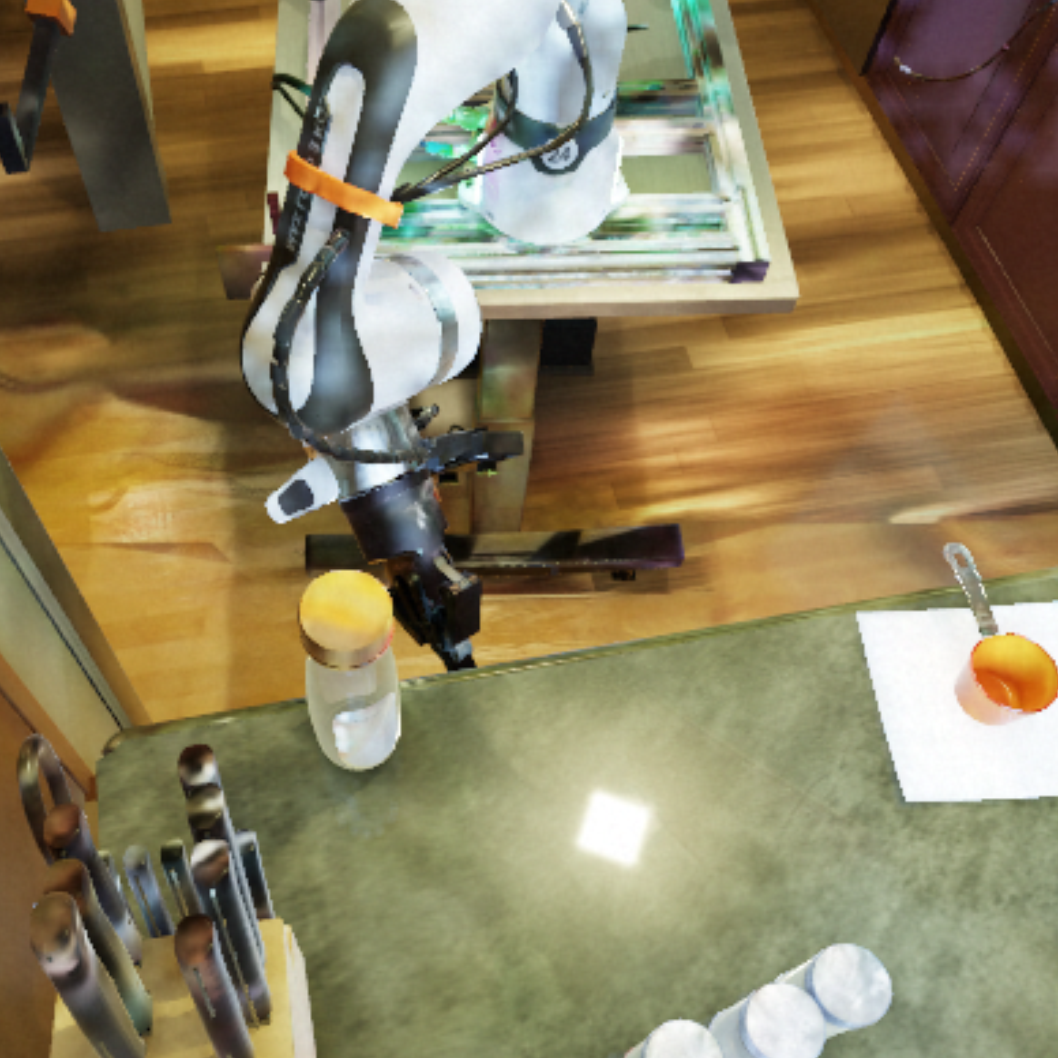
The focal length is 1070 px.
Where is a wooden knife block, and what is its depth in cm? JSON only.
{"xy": [145, 1032], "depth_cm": 46.7}
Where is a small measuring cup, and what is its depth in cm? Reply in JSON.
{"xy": [1023, 669], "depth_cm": 75.9}
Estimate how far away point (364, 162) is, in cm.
59.8
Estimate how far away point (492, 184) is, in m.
1.128
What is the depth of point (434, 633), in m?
0.854
